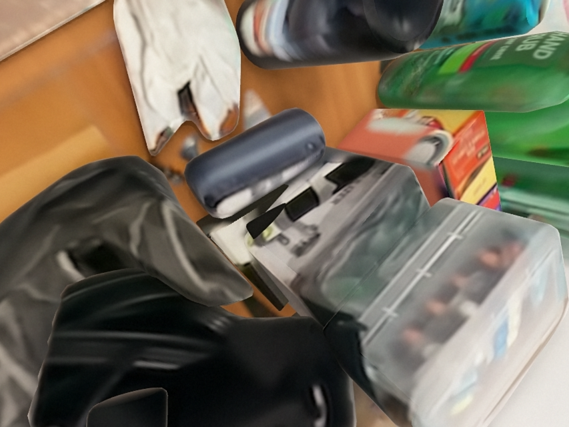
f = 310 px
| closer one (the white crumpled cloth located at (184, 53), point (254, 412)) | point (254, 412) |
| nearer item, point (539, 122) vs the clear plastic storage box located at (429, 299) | the clear plastic storage box located at (429, 299) |
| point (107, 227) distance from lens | 14.9 cm |
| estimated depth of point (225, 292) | 15.5 cm |
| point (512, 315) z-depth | 16.3 cm |
